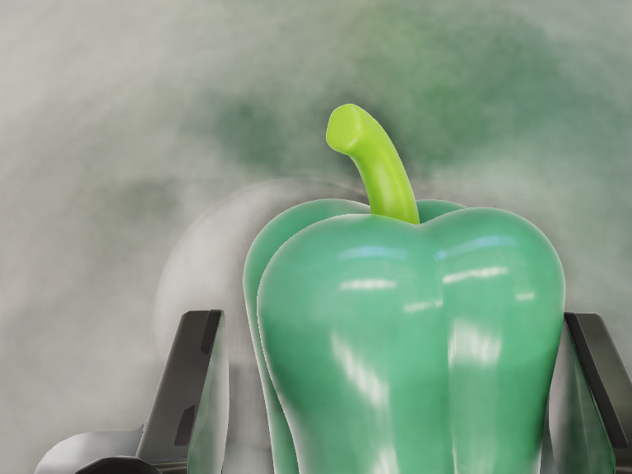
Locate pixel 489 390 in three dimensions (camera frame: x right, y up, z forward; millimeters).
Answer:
(24, -21, 132)

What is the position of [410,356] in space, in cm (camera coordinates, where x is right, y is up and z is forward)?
(1.3, -1.6, 12.7)

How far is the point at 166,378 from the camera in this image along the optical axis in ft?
0.420

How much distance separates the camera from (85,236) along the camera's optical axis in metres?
0.155

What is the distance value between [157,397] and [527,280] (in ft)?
0.170

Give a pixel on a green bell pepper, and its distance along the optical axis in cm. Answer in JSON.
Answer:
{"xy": [399, 288], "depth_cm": 12.6}

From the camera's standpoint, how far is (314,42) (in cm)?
14.8

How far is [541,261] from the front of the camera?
0.131 metres

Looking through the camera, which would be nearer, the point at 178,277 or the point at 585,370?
the point at 585,370

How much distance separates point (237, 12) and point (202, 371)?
0.052m

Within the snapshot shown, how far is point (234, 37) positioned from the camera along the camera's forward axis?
5.69 inches

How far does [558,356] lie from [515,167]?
0.033m

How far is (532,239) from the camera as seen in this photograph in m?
0.133

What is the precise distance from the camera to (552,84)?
0.146 meters

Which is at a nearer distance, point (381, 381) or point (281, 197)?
point (381, 381)

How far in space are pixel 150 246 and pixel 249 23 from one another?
42 millimetres

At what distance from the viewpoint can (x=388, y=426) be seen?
0.424ft

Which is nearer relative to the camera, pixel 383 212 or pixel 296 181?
pixel 383 212
